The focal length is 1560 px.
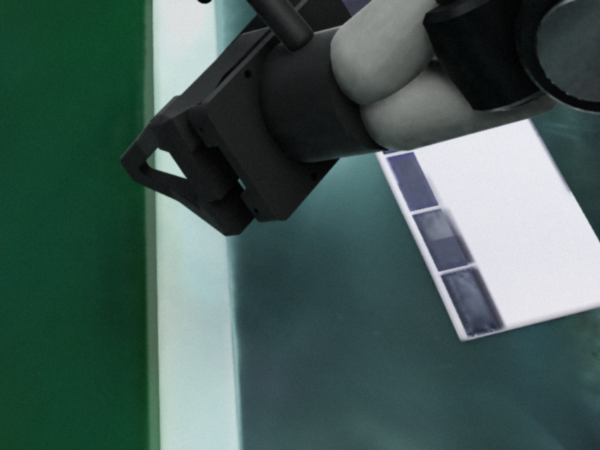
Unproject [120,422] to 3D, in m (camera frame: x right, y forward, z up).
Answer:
(-0.086, 0.753, -0.095)

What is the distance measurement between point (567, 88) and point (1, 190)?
14.51 inches

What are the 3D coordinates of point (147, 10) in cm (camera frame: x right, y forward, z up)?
(-9.2, 94.3, 13.0)

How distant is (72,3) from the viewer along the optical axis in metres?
0.946

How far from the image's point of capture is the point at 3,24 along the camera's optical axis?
0.933 metres

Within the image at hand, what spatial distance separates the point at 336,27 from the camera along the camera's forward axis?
678 mm

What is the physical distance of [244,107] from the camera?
0.681 metres

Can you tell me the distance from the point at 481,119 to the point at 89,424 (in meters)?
0.246

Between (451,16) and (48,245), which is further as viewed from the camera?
(48,245)

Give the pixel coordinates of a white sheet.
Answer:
[489,176]

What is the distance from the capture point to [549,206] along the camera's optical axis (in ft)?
2.753

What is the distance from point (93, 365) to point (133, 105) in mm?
181

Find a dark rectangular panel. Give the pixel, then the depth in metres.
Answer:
[432,223], 0.829 metres

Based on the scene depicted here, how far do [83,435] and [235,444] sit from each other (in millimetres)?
74

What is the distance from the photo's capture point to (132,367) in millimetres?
774

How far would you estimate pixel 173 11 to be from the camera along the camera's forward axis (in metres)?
0.932

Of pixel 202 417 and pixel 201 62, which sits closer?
pixel 202 417

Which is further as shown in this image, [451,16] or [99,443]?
[99,443]

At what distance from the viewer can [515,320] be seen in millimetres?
789
